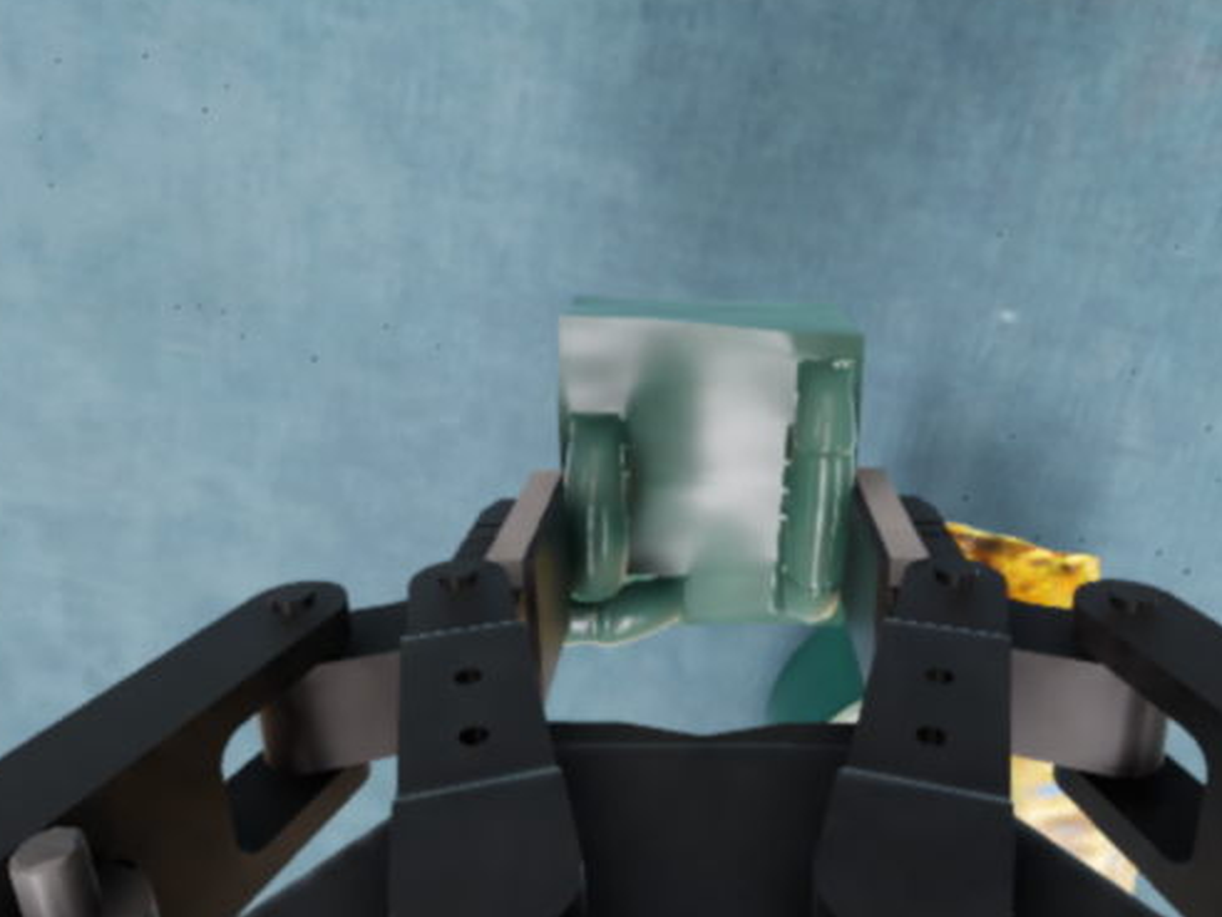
Side to side, the width of the green rectangle at (656, 523) is about 1.7 inches.
The estimated depth of the green rectangle at (656, 523) from the camera is 6.1 inches.
